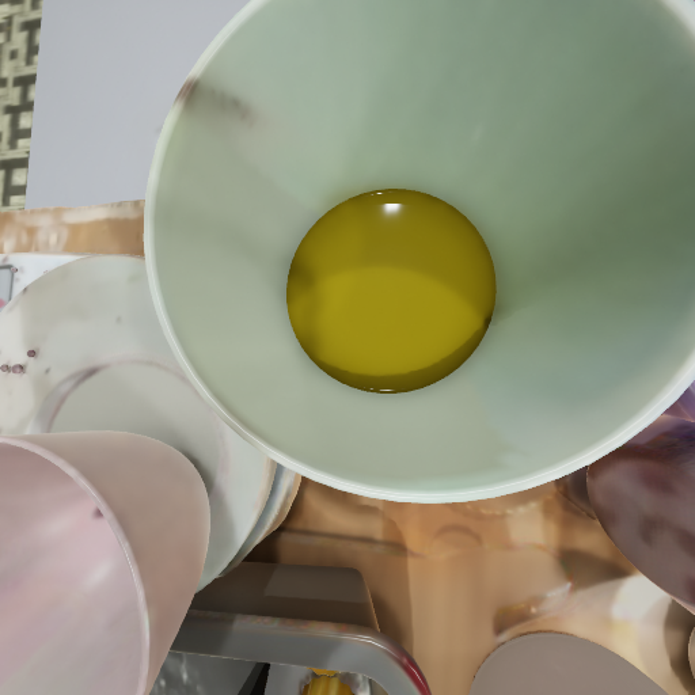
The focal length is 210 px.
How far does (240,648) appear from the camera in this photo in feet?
0.25

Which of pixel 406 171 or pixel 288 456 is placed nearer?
pixel 288 456

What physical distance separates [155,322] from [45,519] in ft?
0.27

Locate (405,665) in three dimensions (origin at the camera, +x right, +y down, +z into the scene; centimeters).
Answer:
(1.9, 10.7, 7.0)

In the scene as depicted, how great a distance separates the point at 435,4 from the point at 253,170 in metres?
0.04

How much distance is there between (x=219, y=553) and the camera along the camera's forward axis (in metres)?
0.09

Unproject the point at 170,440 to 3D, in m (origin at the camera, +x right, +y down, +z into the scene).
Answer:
(-0.076, 0.040, 0.090)

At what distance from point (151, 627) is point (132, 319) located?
0.10 m

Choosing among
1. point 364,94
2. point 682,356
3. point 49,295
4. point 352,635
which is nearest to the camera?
point 682,356

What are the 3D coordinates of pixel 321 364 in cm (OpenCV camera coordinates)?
(-1.0, 0.6, 7.5)

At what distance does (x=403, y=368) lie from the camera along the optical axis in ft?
0.24

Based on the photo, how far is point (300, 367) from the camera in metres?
0.07

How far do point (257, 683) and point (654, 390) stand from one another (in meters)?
0.16

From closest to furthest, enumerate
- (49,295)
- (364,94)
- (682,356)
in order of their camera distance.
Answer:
(682,356), (364,94), (49,295)

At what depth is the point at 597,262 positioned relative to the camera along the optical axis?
0.04m

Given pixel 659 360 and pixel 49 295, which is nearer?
pixel 659 360

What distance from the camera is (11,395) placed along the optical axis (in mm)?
101

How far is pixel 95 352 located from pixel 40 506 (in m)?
0.06

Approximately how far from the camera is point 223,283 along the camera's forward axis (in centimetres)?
4.9

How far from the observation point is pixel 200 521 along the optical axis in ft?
0.22

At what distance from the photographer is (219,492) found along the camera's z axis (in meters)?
0.09
